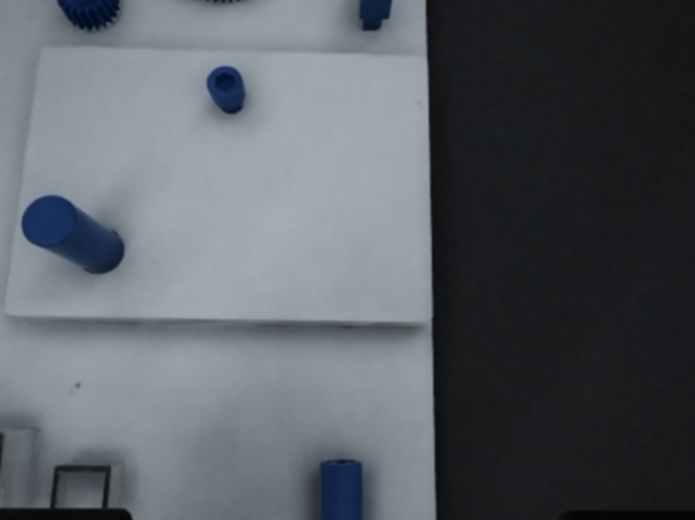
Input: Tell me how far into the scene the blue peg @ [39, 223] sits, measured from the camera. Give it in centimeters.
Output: 15.6 cm
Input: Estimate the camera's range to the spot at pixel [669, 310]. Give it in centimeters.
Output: 21.2 cm
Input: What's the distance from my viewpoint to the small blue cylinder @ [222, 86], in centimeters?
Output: 19.6 cm
